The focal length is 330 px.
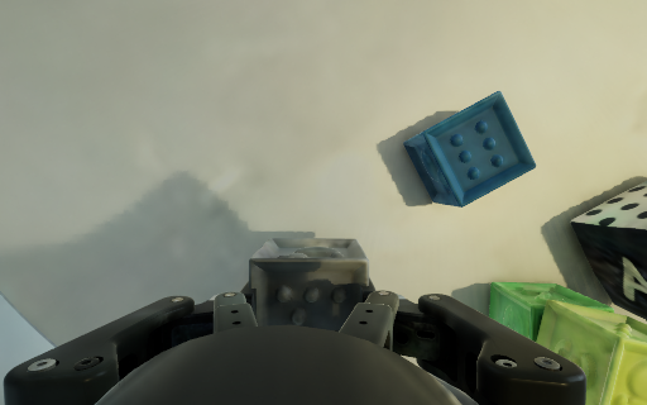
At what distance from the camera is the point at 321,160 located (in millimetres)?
262

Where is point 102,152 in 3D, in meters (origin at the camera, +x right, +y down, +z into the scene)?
(-0.175, -0.040, 0.262)

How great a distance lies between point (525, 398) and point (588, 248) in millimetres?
236

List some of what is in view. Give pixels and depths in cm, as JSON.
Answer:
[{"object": "dark blue building block", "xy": [487, 139], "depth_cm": 21.0}]

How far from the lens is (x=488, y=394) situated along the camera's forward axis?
0.262 ft

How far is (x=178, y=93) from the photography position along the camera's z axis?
0.850 ft

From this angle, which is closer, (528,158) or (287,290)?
(287,290)

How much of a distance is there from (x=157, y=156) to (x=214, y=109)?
0.193 ft

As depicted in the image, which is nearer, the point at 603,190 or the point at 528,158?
the point at 528,158

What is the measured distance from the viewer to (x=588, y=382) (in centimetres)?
17.5

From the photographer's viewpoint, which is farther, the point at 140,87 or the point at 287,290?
the point at 140,87

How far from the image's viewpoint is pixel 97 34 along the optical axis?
0.841ft

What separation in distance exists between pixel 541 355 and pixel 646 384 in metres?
0.136

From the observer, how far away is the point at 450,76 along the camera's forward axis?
0.258 meters

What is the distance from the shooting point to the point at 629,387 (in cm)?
16.4

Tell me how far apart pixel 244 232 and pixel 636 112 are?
1.063 feet

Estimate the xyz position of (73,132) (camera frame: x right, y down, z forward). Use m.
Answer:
(-0.197, -0.055, 0.261)

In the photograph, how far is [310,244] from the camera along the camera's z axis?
0.197 metres
